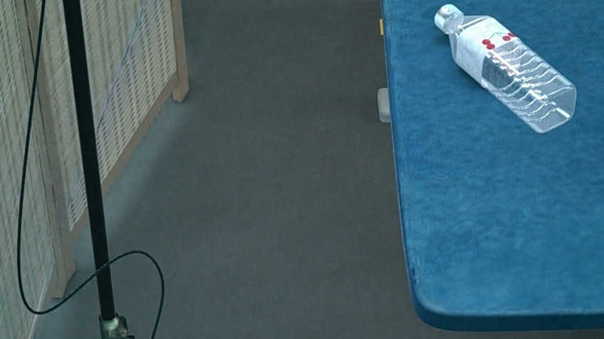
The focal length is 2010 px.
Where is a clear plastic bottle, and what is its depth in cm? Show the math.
Location: (477, 35)
Opposite edges: (490, 91), (528, 46)
Span in the image = √((528 − 490)² + (91 − 46)²) = 59 px
Real span ≈ 7.1 cm
Distance = focal length × real span / span in the image = 2010 × 7.1 / 59 = 241.9 cm
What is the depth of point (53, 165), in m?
3.114
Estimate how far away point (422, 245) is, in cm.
228.9
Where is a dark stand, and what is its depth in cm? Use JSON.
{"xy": [86, 140], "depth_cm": 215.5}
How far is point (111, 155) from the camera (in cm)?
334.6
